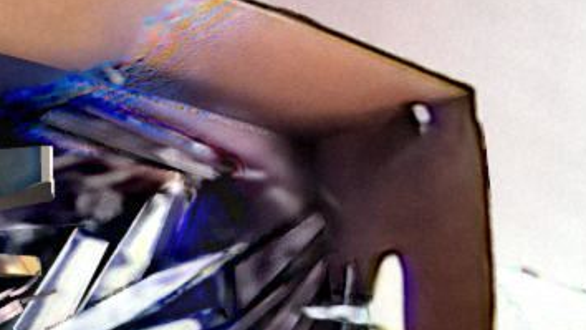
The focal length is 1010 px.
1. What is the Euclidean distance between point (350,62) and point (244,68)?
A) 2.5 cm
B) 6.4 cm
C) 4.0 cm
B
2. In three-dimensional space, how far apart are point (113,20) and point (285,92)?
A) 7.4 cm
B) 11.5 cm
B
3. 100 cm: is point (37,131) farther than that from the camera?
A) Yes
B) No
B
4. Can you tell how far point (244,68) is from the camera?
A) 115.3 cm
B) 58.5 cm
B
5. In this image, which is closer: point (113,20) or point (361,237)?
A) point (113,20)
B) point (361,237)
A
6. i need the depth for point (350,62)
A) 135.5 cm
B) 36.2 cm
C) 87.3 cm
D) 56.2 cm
D
